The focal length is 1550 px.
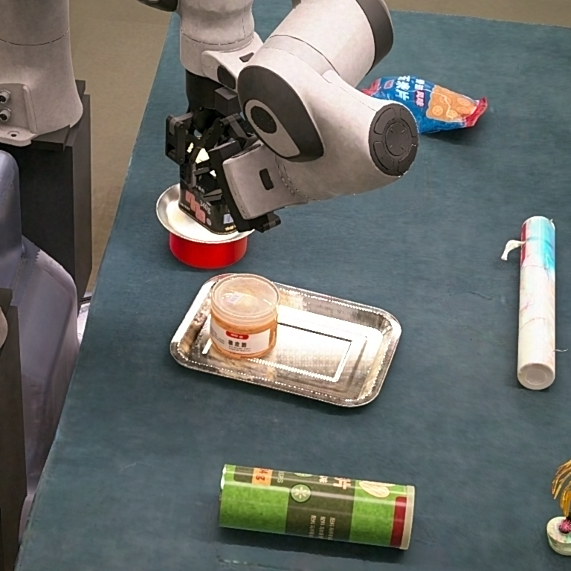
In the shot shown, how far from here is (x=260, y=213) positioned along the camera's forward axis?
155.7 centimetres

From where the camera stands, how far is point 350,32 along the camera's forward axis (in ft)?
4.867

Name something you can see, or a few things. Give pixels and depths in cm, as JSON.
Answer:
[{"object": "round metal tray", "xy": [172, 215], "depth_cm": 200.8}, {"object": "jar", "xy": [237, 336], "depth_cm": 184.0}, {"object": "rectangular metal tray", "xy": [320, 358], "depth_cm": 187.8}, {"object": "plastic bag roll", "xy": [540, 244], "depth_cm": 201.7}]

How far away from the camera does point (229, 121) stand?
1663 millimetres

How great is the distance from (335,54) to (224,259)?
1.882 ft

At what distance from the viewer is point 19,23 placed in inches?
82.68

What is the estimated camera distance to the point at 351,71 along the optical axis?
4.880 ft

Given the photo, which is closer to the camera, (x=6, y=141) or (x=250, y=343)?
(x=250, y=343)

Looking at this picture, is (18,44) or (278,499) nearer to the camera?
(278,499)

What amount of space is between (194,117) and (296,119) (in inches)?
17.31

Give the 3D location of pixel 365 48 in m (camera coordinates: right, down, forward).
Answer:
(0.077, -0.229, 1.496)

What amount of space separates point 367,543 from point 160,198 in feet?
1.964

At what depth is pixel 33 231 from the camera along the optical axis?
7.557 ft

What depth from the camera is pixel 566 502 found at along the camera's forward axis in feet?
5.294

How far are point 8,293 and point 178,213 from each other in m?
0.249

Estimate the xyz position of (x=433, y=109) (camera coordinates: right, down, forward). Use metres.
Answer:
(0.219, -0.259, 2.281)

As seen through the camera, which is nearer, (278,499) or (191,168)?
(278,499)

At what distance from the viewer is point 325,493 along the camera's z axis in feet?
5.307
